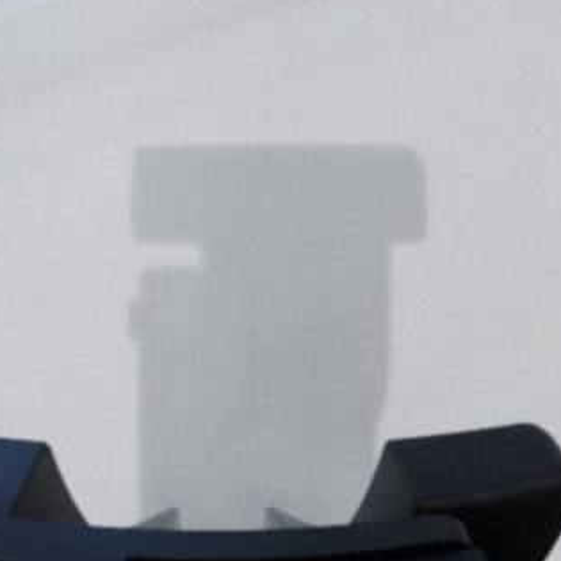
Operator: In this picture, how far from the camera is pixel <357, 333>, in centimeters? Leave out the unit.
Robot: 17
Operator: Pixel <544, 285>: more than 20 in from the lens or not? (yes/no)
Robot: No.
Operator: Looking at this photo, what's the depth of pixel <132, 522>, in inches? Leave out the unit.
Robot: 7
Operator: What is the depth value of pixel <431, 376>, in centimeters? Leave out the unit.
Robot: 18
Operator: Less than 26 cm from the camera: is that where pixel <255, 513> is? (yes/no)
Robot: Yes.
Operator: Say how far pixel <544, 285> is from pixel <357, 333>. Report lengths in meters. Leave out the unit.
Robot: 0.07
